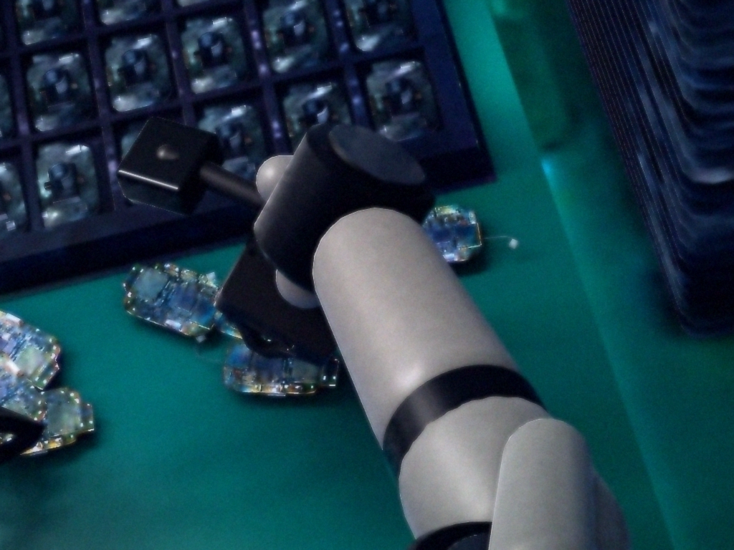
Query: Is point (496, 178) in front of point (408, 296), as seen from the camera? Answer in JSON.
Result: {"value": false}
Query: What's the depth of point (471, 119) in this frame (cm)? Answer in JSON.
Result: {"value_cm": 129.6}
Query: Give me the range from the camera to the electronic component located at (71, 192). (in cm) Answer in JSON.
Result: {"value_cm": 127.0}
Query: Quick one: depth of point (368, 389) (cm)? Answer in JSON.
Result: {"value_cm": 81.0}
